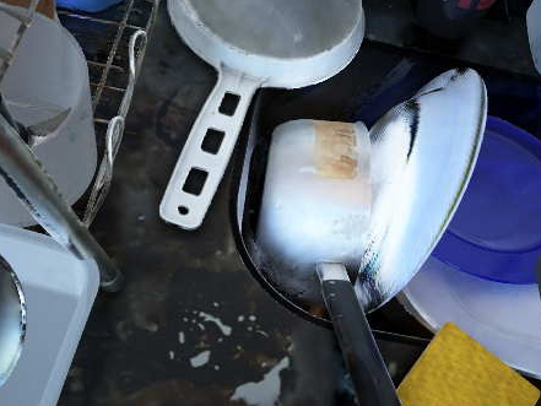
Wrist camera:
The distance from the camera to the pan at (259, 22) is 47.7 cm.
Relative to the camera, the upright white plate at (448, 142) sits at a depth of 44.8 cm.
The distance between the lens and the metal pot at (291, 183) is 47.2 cm.
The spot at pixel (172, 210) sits 44.1 cm from the camera.
